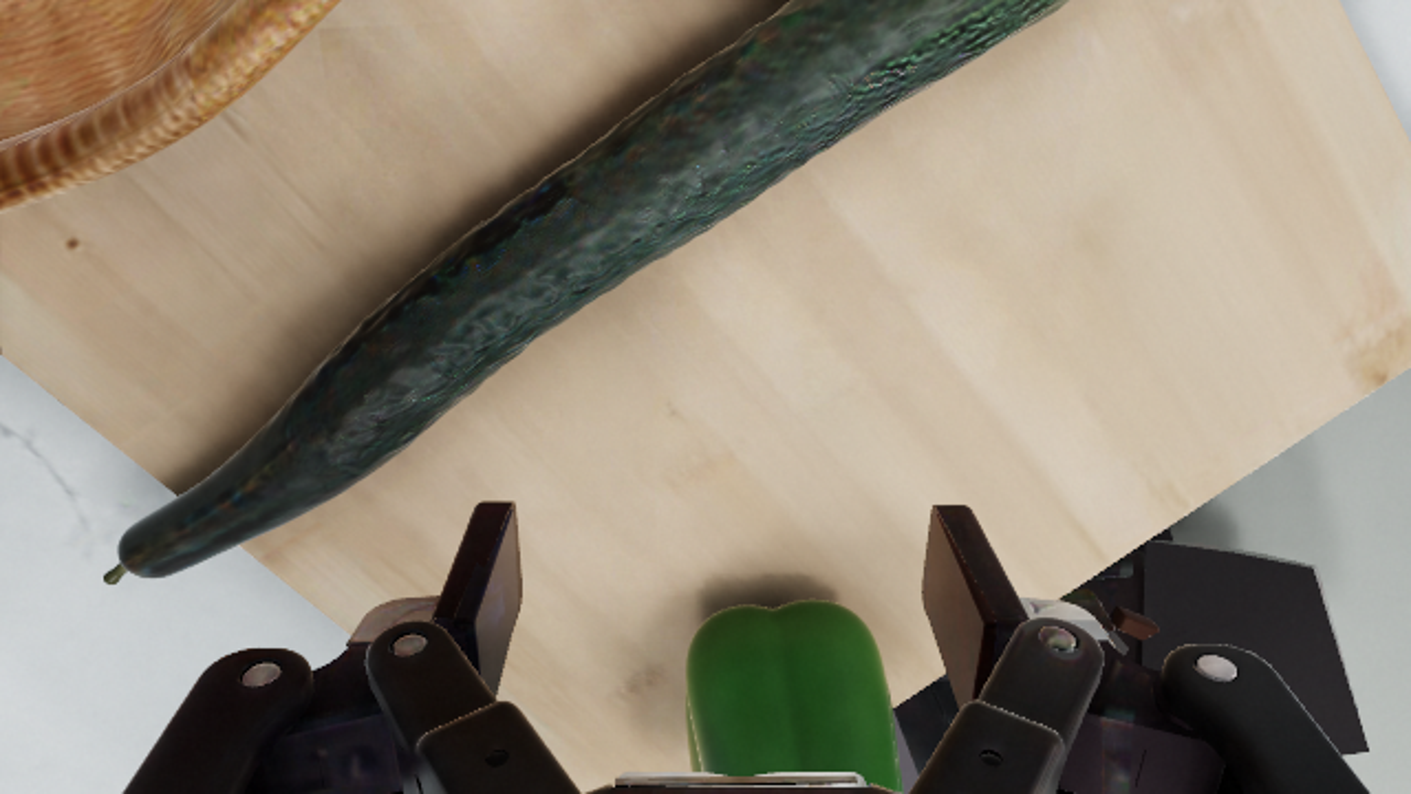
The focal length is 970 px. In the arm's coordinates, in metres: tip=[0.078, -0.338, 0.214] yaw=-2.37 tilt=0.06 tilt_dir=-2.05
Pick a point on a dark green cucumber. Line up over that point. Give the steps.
Dark green cucumber: pixel (741, 95)
Spot straight below the gripper: (698, 327)
Error right in the image ≈ 0.010 m
Error up in the image ≈ 0.070 m
Image right, in the arm's axes = (cos(yaw), sin(yaw)) = (cos(-2.37), sin(-2.37)) = (-0.717, -0.697)
Image up, in the arm's axes = (-sin(yaw), cos(yaw)) = (0.697, -0.717)
Move = error right * image right + error up * image up = 0.010 * (-0.717, -0.697) + 0.070 * (0.697, -0.717) = (0.042, -0.057) m
Target = tip + move = (0.078, -0.338) + (0.042, -0.057) = (0.120, -0.395) m
Distance to move = sqrt(0.042^2 + (-0.057)^2) = 0.071 m
Lined up before the move (within 0.02 m)? 0.071 >= 0.02, so no
